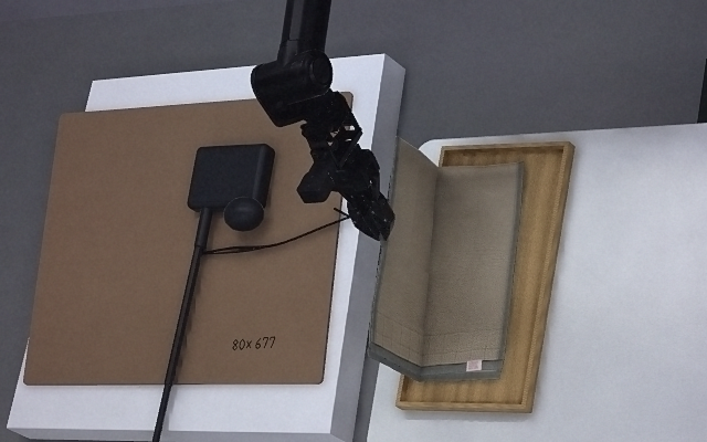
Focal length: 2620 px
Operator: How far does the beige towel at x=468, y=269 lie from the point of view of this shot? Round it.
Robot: around 4.6 m
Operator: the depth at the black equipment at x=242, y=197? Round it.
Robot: around 5.8 m
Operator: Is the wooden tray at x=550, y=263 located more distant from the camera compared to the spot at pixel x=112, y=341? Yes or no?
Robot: no
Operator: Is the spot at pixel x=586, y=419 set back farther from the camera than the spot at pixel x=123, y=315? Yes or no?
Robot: no
